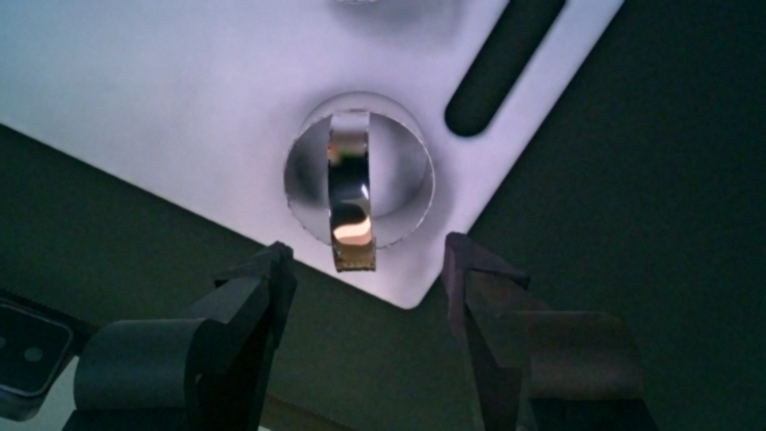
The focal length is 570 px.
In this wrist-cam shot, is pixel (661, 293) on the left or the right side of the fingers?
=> Right, that's it.
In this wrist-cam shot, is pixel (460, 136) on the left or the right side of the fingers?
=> Right, that's it.
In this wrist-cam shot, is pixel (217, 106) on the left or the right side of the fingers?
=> Left, that's it.
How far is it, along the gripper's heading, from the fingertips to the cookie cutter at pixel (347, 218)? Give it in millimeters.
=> Roughly 24 millimeters ahead of the tips.
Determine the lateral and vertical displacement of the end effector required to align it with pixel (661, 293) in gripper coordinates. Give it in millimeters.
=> Shift 157 millimeters to the right and 87 millimeters down.
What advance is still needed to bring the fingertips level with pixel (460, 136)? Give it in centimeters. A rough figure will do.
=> 11 centimeters in the pointing direction.
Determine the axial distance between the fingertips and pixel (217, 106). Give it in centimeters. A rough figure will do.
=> About 10 centimeters along the axis.
